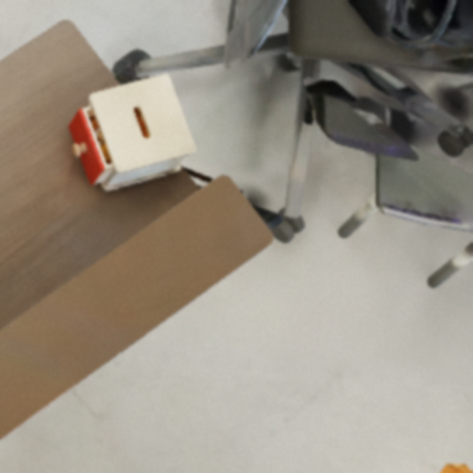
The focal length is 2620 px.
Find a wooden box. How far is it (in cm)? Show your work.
Position in the image: (109, 114)
Endpoints: (72, 149), (184, 118)
Size in pixels = √((184 − 72)² + (149 − 118)²) = 116 px
Real size ≈ 20.1 cm
Distance = focal length × real size ÷ size in pixels = 2620 × 20.1 ÷ 116 = 454.0 cm
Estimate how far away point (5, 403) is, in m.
4.292
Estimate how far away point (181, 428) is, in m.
5.227
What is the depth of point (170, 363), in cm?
526.2
